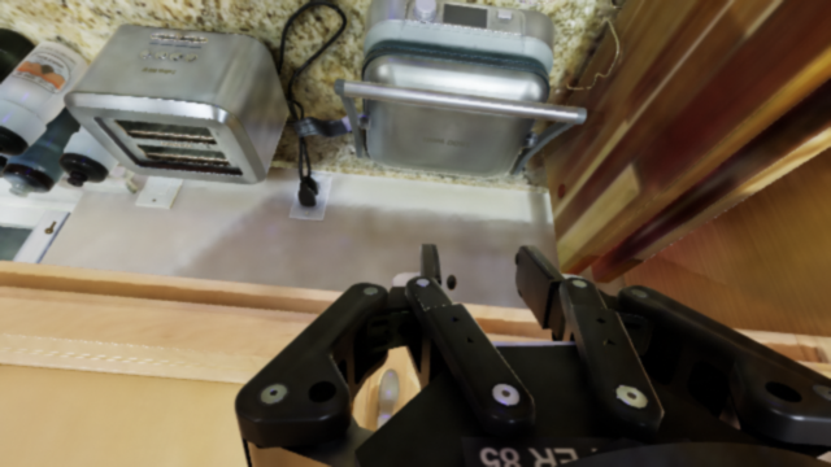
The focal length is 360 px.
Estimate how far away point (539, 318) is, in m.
0.143
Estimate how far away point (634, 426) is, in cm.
6.8
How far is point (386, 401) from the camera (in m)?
0.263
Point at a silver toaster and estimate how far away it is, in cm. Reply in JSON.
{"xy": [138, 91], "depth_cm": 52.2}
